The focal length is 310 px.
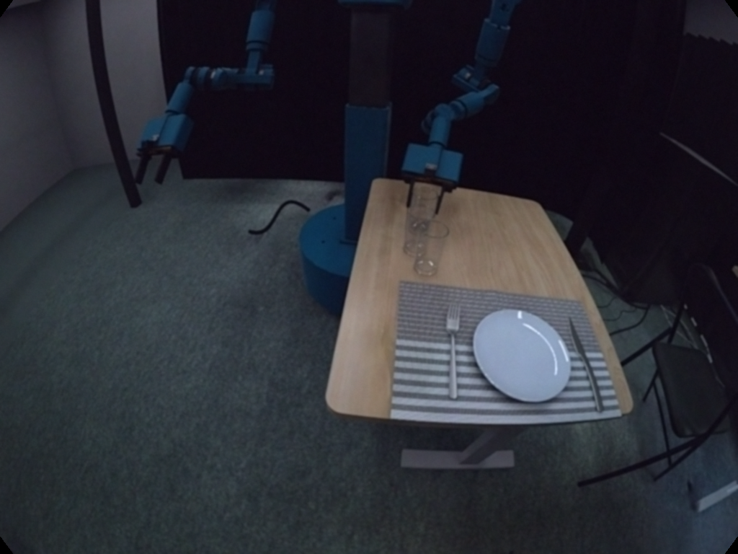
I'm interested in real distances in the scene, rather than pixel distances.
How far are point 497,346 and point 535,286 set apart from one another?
237 millimetres

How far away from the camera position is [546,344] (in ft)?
1.74

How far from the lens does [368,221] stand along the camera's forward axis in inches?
32.25

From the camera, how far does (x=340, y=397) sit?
0.46 m

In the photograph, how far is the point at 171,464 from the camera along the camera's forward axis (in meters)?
0.79

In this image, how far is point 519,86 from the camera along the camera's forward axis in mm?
1272

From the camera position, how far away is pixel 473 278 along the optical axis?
0.68 meters

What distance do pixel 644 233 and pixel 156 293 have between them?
9.091ft

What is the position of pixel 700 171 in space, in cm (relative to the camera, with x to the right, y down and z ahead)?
(164.0, -52.3, 83.6)

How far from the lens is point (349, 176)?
1.08m

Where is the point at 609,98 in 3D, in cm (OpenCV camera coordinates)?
(135.8, -100.8, 117.6)

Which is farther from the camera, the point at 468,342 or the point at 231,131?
the point at 231,131

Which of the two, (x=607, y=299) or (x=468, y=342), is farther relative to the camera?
(x=607, y=299)

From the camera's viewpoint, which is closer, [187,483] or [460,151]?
[187,483]

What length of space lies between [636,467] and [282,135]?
87.84 inches

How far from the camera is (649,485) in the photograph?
27.38 inches

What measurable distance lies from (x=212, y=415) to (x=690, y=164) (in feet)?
8.09
